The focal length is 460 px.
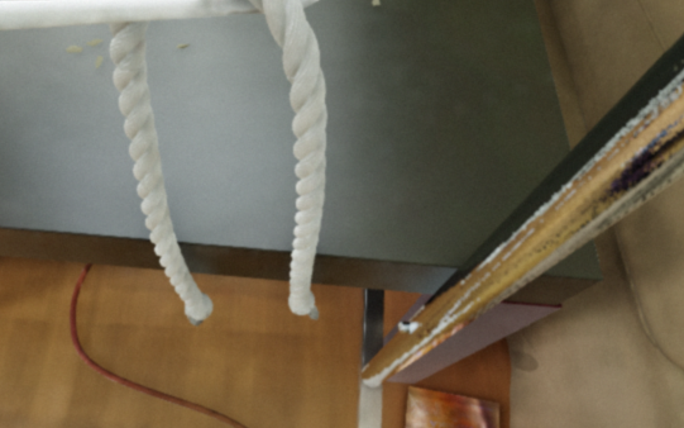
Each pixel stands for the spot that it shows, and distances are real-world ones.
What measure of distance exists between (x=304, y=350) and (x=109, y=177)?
473mm

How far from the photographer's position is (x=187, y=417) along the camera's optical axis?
2.008 ft

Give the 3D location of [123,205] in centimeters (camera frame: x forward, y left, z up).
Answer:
(25.5, 13.0, 0.5)

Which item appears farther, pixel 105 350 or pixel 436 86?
pixel 105 350

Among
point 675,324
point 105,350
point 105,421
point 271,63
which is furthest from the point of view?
point 105,350

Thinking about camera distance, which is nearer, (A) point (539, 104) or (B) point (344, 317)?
(A) point (539, 104)

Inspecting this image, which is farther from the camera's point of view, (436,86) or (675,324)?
(675,324)

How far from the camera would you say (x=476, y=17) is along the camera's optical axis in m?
0.359

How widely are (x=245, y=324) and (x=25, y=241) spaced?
44.9 centimetres

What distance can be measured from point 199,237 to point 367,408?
1.180 feet

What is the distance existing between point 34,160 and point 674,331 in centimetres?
45.4

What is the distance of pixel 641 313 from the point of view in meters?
0.401

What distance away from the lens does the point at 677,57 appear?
111mm

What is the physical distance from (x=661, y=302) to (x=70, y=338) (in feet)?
2.290

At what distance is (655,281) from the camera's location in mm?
378

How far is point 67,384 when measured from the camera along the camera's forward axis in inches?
23.95

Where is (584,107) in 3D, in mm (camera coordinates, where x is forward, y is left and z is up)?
(475, -229, 104)

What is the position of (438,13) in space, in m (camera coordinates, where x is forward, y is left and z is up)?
(0.357, -0.069, 0.153)

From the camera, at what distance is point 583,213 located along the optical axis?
0.500 ft

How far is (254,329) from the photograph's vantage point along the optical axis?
676 mm

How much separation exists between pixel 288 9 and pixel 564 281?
0.221 meters

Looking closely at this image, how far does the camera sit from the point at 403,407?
656mm

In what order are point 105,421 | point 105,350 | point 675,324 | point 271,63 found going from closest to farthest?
point 271,63
point 675,324
point 105,421
point 105,350
